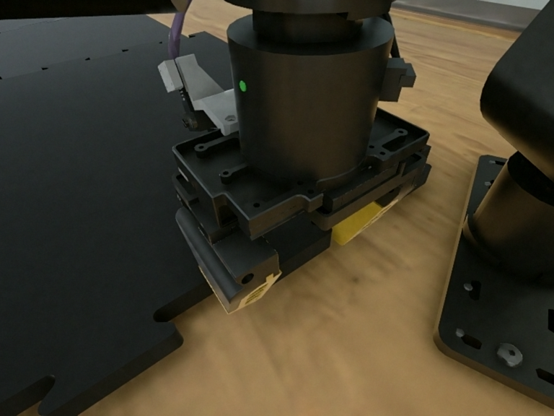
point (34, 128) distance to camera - 31.6 centimetres
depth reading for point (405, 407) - 16.0 centimetres
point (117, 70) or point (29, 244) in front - point (29, 244)
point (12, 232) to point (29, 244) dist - 2.2 centimetres
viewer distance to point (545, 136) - 12.6 centimetres
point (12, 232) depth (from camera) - 21.6 centimetres
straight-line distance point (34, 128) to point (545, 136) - 42.5 centimetres
